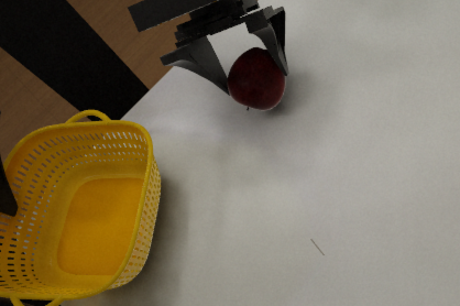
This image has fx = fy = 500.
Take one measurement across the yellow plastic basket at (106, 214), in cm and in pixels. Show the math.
Actual span ≈ 20.5 cm
Opposite edges: (44, 300), (104, 113)
Span in pixels = √((104 − 44)² + (300 − 113)²) = 196 px
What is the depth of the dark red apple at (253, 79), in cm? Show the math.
Actual span ≈ 7.2 cm
Opposite edges: (238, 57), (272, 107)
Span in pixels = √((272 − 238)² + (107 − 57)²) = 60 px
Depth = focal length × actual span / span in pixels = 500 × 7.2 / 60 = 60.0 cm
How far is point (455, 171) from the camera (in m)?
0.526
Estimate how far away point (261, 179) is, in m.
0.582
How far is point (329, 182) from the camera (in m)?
0.558
